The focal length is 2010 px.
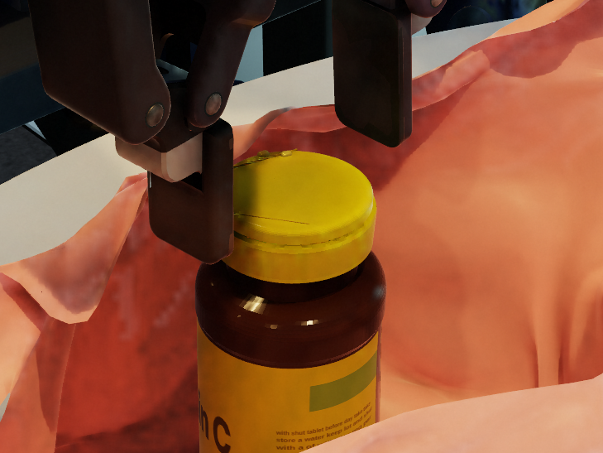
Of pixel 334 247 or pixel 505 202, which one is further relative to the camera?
pixel 505 202

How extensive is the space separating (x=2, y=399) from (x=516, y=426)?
119 mm

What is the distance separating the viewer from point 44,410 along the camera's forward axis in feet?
1.62

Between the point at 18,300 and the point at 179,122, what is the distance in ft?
0.21

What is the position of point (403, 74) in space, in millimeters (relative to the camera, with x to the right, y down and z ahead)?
(25, -38, 497)

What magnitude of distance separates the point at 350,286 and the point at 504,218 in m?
0.08

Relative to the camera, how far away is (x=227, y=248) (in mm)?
466

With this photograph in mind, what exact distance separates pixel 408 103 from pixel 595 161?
8.1 centimetres

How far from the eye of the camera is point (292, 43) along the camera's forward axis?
5.414ft

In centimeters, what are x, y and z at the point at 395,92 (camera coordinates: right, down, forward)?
(2.3, -3.3, 49.9)

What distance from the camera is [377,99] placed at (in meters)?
0.51

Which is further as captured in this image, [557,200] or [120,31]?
[557,200]

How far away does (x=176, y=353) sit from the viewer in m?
0.57

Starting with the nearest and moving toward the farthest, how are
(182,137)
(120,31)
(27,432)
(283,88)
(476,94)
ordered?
(120,31) < (182,137) < (27,432) < (476,94) < (283,88)

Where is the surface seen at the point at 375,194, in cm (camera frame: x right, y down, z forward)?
(2.1, -0.9, 57.1)

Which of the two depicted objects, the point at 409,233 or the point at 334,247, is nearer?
the point at 334,247

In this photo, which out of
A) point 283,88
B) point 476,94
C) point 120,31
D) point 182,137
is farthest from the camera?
point 283,88

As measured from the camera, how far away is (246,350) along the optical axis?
496mm

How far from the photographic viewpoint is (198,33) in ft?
1.46

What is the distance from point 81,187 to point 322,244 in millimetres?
227

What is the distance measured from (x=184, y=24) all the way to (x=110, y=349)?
0.420 feet

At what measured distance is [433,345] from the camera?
58.6 cm

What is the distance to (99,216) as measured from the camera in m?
0.49
